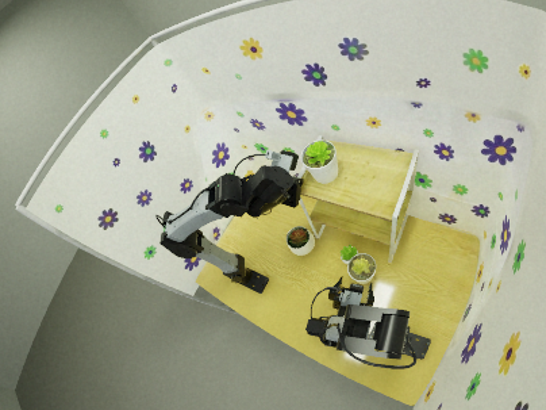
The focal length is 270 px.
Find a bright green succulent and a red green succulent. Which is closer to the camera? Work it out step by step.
Bright green succulent: at (312, 158), depth ≈ 66.1 cm
Red green succulent: at (300, 234), depth ≈ 92.1 cm
Compare the depths: 66.1 < 92.1
Closer to the camera: bright green succulent
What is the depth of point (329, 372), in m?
1.23
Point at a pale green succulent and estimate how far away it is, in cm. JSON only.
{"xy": [362, 268], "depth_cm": 74.1}
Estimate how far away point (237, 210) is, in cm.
55.8
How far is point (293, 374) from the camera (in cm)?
130.5
